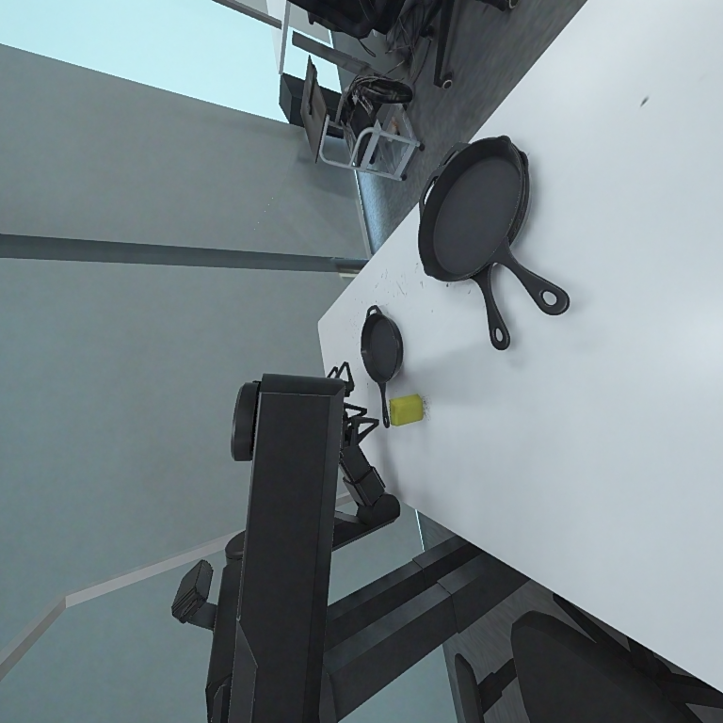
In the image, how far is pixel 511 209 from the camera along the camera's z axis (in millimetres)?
403

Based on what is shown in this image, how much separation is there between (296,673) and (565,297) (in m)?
0.485

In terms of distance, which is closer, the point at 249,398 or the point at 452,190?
the point at 249,398

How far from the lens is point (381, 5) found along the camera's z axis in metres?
1.085

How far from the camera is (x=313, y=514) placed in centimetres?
24.1

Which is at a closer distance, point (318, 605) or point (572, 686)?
point (318, 605)

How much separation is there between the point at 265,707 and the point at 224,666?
16.7 cm

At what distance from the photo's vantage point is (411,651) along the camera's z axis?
1.566 ft

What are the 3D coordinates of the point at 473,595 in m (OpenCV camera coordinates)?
(0.242, 0.503, 0.549)

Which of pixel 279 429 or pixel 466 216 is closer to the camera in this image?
pixel 279 429

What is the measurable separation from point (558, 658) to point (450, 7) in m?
2.686

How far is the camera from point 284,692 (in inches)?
8.99

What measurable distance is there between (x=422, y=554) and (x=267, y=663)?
0.548m

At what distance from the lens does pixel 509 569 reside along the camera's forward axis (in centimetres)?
60.0

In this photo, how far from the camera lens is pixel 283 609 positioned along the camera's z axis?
0.755 feet

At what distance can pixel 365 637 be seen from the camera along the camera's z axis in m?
0.469

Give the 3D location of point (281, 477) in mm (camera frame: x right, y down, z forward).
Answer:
(-73, 106, 233)
